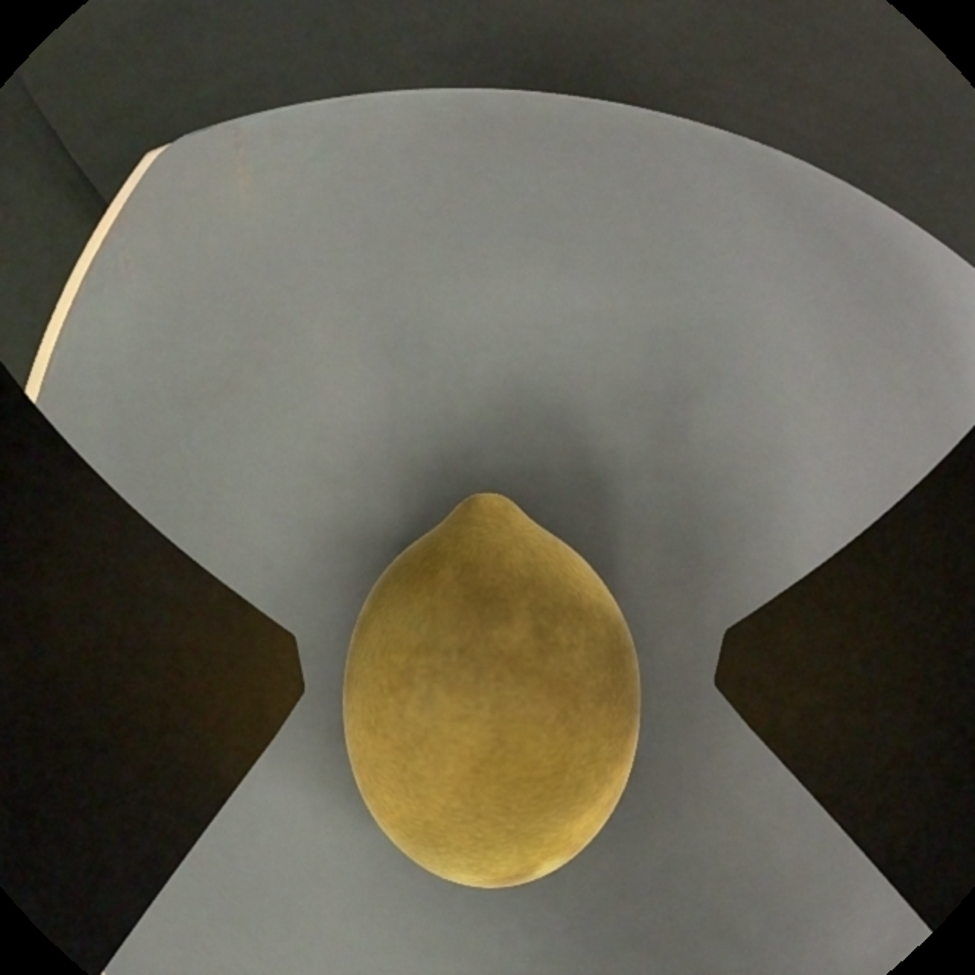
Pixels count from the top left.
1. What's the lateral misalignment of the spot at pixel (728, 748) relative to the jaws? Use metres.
Right 0.075 m.
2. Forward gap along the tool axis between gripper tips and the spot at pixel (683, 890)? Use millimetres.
14 mm.
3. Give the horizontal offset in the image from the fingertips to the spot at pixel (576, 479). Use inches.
Right 0.9 in.
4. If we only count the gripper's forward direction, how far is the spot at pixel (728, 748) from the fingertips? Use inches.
1.4 in.
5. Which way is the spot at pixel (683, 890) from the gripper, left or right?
Right.
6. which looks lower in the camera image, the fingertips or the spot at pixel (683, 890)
The spot at pixel (683, 890).
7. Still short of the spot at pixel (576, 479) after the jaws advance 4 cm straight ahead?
Yes.
